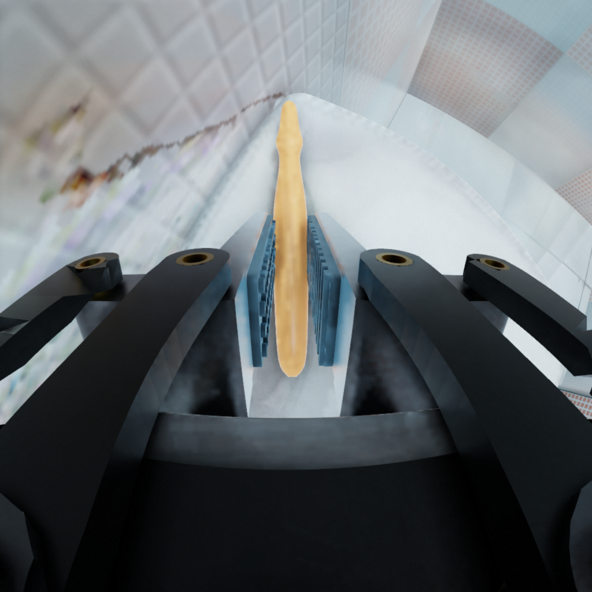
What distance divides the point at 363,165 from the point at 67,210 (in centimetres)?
12.5

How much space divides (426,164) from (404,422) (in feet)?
0.480

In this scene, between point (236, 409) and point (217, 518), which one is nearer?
point (217, 518)

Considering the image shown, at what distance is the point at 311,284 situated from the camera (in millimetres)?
88

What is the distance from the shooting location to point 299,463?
0.021m

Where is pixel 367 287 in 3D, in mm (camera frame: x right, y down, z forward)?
(10, -1, 43)

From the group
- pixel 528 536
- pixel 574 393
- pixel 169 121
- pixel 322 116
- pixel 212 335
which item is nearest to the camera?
pixel 528 536

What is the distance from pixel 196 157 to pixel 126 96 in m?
0.052

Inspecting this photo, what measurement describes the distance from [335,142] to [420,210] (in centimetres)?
5.4

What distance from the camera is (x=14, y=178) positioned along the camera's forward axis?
0.149 feet

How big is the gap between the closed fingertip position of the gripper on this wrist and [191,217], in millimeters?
60

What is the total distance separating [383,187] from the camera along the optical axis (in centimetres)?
13.4

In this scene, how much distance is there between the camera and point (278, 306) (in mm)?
108

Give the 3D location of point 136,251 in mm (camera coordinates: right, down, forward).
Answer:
(-65, -18, 111)

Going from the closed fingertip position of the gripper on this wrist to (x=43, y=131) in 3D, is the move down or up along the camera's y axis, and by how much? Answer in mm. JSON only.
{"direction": "up", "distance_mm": 20}

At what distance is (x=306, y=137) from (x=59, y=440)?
15.4 centimetres

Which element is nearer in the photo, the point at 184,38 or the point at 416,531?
the point at 416,531

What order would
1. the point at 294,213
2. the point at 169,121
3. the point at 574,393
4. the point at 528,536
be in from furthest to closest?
the point at 574,393 → the point at 294,213 → the point at 169,121 → the point at 528,536

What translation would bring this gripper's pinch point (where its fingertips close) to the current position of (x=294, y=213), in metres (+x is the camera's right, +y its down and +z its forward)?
(0.001, -0.012, 0.001)

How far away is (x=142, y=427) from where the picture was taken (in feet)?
0.063

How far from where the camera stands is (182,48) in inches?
2.72

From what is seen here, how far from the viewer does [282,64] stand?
12.7cm

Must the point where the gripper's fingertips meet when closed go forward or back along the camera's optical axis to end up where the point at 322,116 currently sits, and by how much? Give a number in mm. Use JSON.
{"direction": "forward", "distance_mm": 27}

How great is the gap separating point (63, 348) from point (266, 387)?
0.287 feet

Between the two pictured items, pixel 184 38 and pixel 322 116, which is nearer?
pixel 184 38

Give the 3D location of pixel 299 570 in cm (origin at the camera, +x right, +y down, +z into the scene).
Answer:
(0.0, 1.6, 1.2)

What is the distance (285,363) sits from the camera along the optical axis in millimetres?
106
